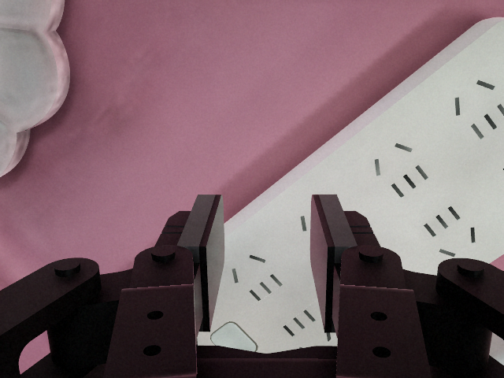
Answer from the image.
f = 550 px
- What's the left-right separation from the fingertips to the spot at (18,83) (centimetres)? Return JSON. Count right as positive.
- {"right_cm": -11.7}
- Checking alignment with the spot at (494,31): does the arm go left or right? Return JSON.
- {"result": "right"}
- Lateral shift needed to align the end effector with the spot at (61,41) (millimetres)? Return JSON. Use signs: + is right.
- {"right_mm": -97}
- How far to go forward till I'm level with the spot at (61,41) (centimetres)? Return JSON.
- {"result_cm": 12.4}
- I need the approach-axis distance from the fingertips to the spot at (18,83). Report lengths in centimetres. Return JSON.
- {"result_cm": 11.8}
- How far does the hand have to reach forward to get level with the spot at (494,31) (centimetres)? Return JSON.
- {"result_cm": 9.5}
